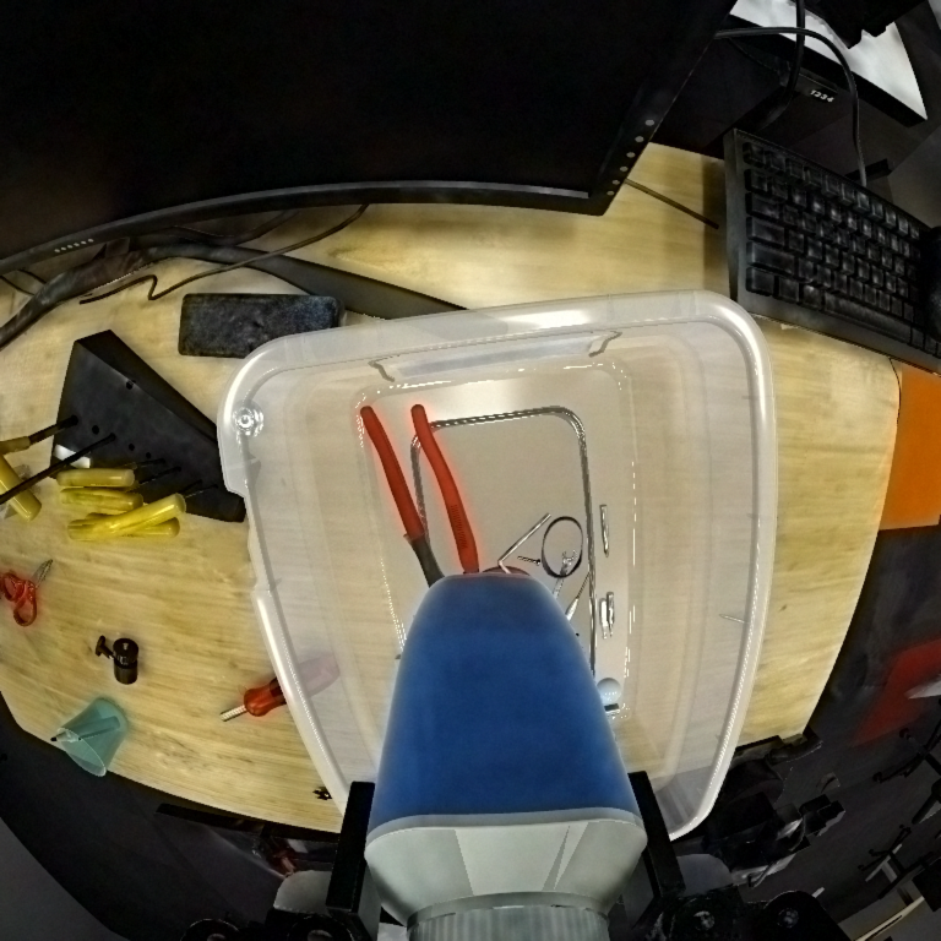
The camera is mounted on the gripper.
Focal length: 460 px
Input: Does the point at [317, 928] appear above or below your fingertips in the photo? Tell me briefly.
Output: The point at [317, 928] appears below the fingertips in the photo.
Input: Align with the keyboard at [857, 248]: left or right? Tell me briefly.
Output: From what I can see, right.
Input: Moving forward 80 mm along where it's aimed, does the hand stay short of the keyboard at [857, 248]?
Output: yes
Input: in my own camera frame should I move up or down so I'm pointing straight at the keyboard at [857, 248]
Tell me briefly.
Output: Looks like up.
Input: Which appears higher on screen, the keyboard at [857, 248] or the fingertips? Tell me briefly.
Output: In the camera image, the keyboard at [857, 248] appears higher than the fingertips.
